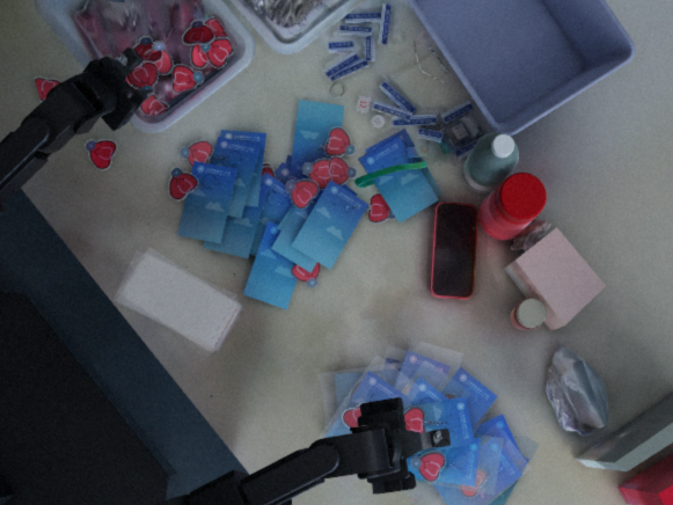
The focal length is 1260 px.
[request] The phone near x=451, y=221: less than 3.8 m from camera?
[reply] yes
[request] If I'm looking through this camera, how far away is the small carton near x=542, y=277 (meters)?
[reply] 2.07 m
[request] What depth does the camera see pixel x=238, y=68 at (meters)?
[reply] 2.13 m
[request] please estimate depth for the loose red heart near x=108, y=149
(Unit: meters)
[reply] 2.18 m
[request] So is the bagged keychain card near x=430, y=380 further from the camera than 1 m, would you say?
[reply] yes
[request] Distance between the bagged keychain card near x=430, y=380 and pixel x=170, y=372 please
(Unit: meters)
[reply] 0.44 m
